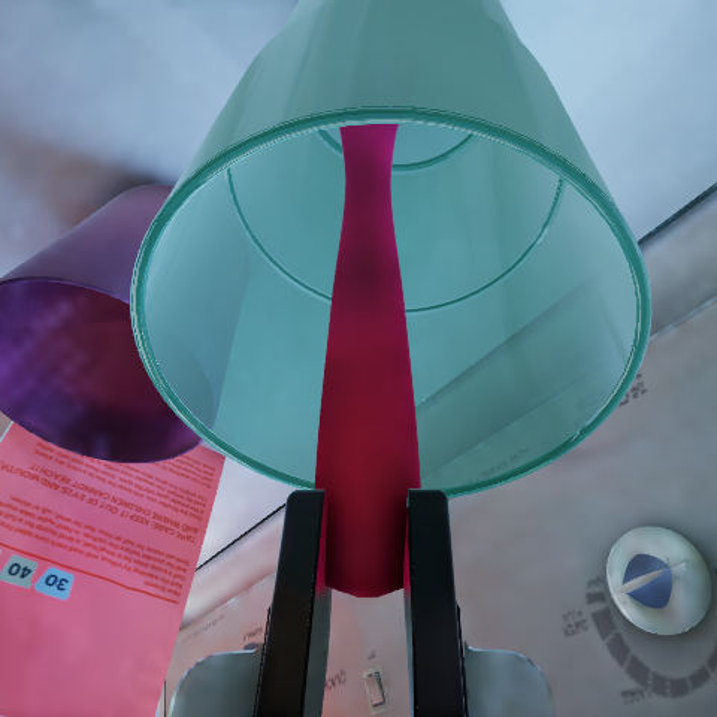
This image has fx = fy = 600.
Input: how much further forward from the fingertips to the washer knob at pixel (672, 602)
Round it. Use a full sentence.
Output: In the pointing direction, the distance still to close between the jaws and the washer knob at pixel (672, 602) is 0.04 meters.
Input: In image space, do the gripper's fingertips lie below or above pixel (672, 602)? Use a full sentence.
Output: The gripper's fingertips appear above pixel (672, 602) in the image.
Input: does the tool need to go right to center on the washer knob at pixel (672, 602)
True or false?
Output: True.
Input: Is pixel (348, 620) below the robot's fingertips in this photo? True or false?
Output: True.
